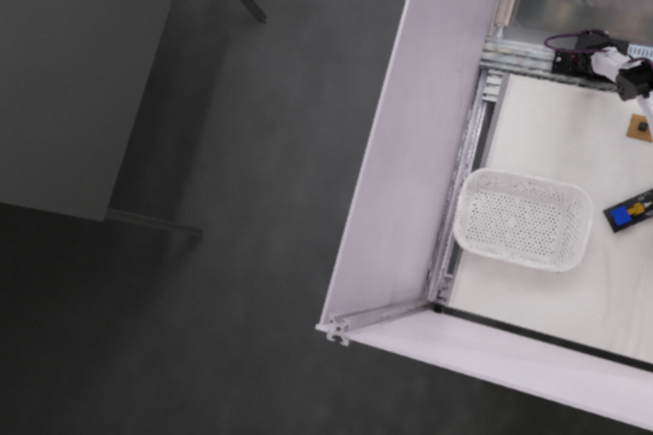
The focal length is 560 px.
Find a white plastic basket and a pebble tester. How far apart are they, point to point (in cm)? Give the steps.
White plastic basket: pixel (473, 192), depth ~ 161.5 cm
Pebble tester: pixel (643, 209), depth ~ 151.4 cm
Gap in the image plane ~ 44.6 cm
Depth gap = 161.5 - 151.4 = 10.1 cm
Straight-line distance = sqrt(gap in the image plane**2 + depth gap**2) = sqrt(44.6**2 + 10.1**2) = 45.7 cm
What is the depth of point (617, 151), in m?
1.561
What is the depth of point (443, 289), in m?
1.625
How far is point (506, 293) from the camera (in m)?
1.566
